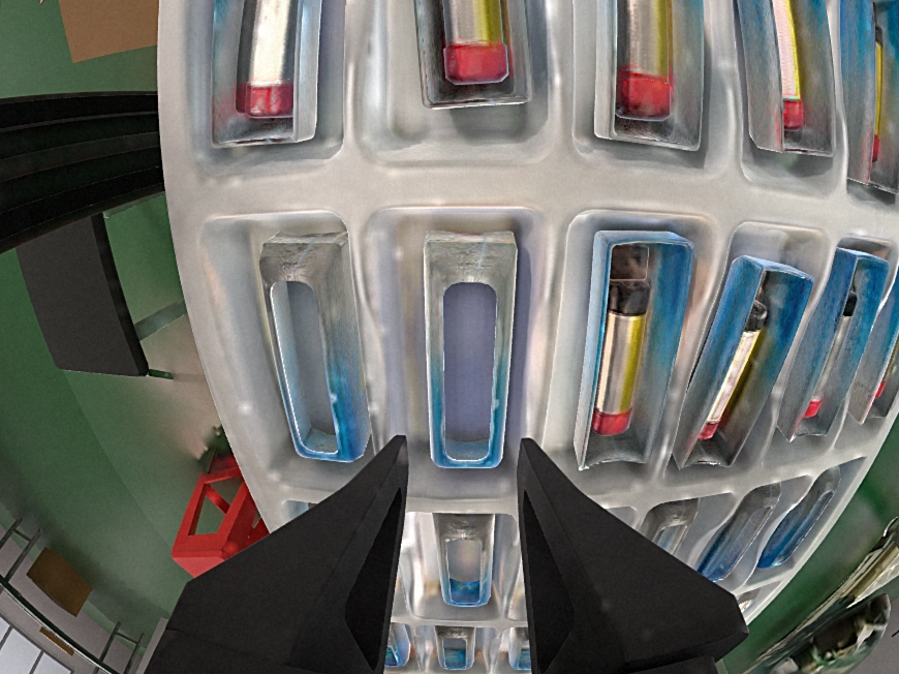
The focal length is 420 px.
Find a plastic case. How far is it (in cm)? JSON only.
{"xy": [439, 254], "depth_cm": 10.8}
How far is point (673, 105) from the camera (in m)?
0.100
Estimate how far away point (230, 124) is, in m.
0.097
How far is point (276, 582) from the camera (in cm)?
4.4
